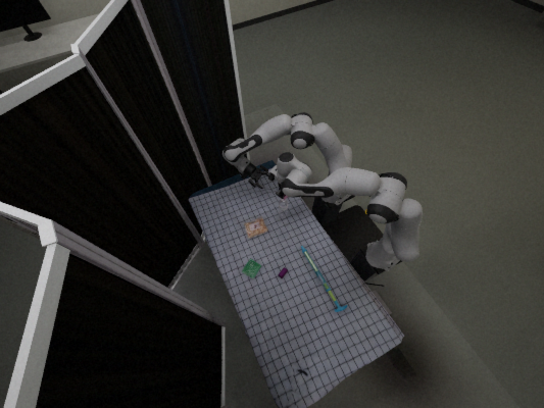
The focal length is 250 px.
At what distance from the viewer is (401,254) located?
3.833 feet

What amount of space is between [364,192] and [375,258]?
63.2cm

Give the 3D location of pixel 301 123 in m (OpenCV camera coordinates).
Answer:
(0.149, -0.403, 1.268)

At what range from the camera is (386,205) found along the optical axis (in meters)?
0.963

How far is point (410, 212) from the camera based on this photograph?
3.244 feet

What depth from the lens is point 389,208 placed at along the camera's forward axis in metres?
0.958

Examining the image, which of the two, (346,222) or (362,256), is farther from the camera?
(346,222)

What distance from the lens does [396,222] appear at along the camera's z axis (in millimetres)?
1064

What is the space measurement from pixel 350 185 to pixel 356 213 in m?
1.351

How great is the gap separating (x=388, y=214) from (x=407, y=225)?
145 mm

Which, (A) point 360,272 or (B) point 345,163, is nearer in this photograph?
(B) point 345,163

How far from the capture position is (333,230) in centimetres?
219.0

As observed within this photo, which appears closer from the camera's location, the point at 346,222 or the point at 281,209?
the point at 281,209

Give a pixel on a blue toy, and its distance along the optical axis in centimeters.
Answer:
(313, 267), 148.8 centimeters

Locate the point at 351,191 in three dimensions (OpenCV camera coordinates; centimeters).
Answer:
(31.7, -5.1, 101.3)

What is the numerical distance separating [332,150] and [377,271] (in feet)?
2.481

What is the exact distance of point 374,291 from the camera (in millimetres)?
2053

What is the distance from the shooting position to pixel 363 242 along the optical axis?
213.0 centimetres
